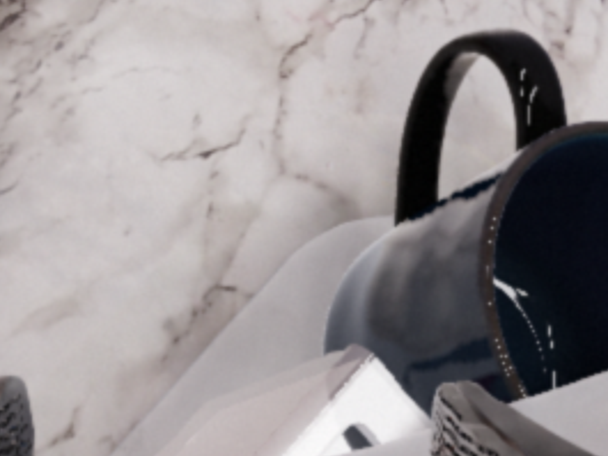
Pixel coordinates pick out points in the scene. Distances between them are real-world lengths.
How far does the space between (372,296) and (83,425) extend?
79 millimetres

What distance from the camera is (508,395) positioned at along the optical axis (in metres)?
0.280

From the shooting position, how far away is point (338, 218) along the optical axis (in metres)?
0.381

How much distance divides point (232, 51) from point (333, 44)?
3.4 centimetres

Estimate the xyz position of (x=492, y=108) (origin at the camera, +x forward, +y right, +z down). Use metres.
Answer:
(0.418, 0.059, -0.038)

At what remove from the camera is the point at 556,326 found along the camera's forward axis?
387 millimetres

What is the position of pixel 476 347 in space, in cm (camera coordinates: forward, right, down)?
(28.5, 3.7, 2.6)

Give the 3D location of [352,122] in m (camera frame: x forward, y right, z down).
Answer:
(0.392, 0.014, -0.031)

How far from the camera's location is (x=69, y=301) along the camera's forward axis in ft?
1.104

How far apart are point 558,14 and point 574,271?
0.356 feet

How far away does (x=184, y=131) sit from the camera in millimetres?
366

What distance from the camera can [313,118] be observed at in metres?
0.386

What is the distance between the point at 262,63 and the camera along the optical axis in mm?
384

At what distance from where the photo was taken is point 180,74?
0.370m

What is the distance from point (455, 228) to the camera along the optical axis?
30.3 centimetres
